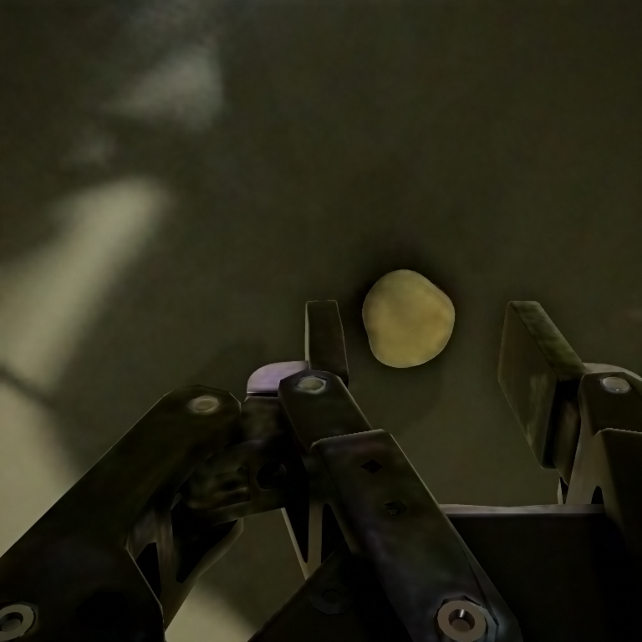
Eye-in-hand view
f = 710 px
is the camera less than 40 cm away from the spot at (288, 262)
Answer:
Yes.
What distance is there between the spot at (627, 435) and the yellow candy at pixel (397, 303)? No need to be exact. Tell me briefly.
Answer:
Just about 8 cm.
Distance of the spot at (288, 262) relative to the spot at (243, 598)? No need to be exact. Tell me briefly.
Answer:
Around 11 cm, point to point.
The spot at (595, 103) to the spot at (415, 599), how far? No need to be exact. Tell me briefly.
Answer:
roughly 13 cm
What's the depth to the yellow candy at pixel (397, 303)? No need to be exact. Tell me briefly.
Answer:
About 17 cm from the camera.
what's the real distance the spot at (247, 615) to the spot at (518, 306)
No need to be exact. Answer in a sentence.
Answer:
My estimate is 14 cm.
